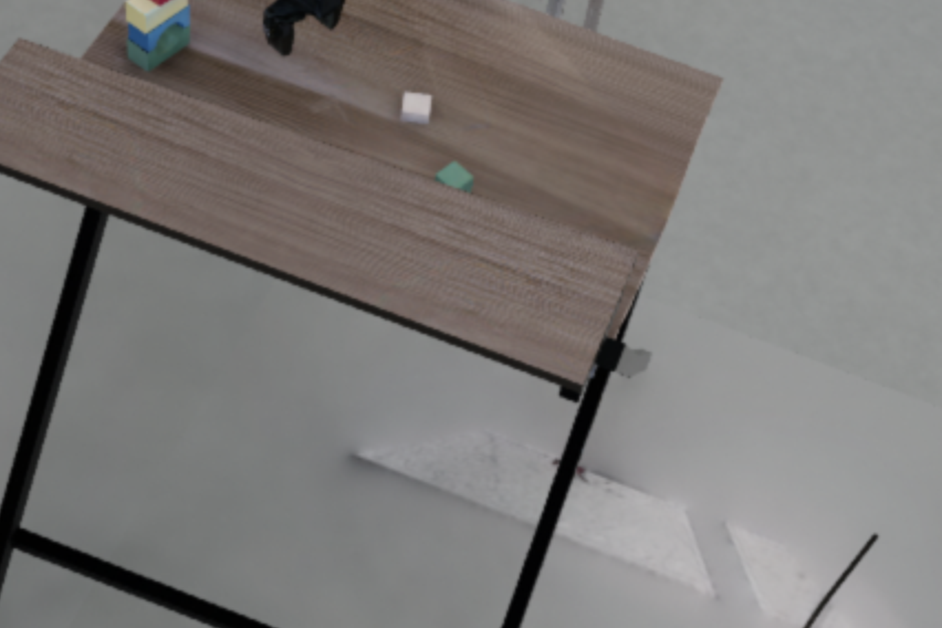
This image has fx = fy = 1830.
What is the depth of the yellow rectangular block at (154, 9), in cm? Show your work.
True size ~ 6.6 cm
Edges: (126, 16), (187, 3)
Size in pixels = sqrt((187 - 126)**2 + (16 - 3)**2) = 62 px
Distance from the camera = focal length * true size / size in pixels = 1830 * 6.6 / 62 = 194.8 cm
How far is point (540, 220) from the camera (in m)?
1.74
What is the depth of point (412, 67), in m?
2.02
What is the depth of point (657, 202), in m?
1.96
